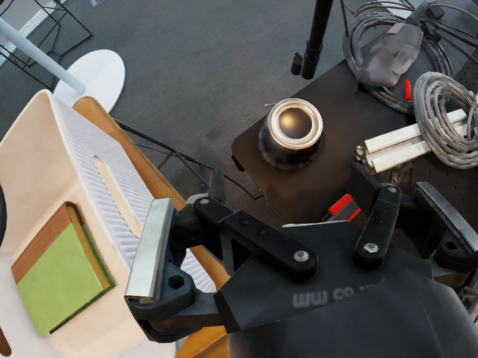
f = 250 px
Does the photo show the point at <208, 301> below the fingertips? yes
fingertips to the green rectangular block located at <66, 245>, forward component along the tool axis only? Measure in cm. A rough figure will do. around 6 cm
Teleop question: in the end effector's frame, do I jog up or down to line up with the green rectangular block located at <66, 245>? down
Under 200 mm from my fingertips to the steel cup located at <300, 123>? yes
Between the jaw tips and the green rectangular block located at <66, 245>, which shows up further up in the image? the jaw tips
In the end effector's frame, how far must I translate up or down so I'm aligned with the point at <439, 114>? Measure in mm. 40 mm up
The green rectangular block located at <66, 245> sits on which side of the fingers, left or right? left
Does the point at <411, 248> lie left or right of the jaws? right
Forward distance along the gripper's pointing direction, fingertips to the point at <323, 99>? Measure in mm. around 171 mm
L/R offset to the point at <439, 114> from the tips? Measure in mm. 212 mm right
